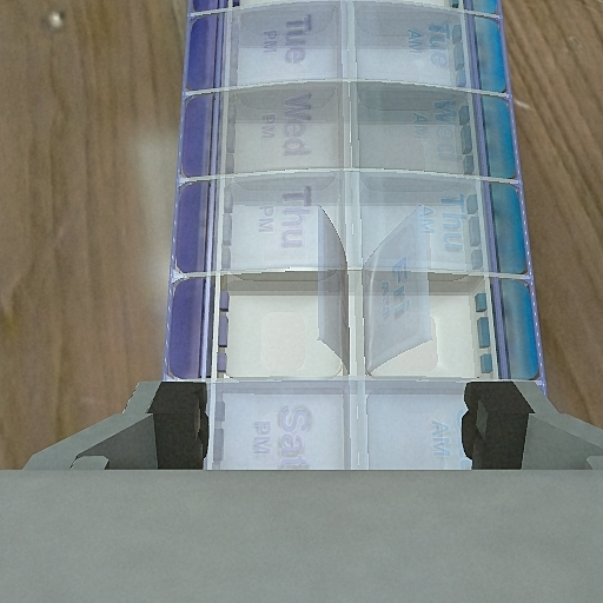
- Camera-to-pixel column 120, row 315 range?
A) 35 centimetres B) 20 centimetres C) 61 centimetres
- B
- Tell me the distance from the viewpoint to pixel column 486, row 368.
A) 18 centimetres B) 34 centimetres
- A
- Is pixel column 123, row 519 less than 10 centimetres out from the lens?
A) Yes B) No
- A
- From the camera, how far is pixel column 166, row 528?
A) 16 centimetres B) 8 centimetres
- B
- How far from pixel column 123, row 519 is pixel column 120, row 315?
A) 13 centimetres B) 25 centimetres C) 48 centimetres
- A
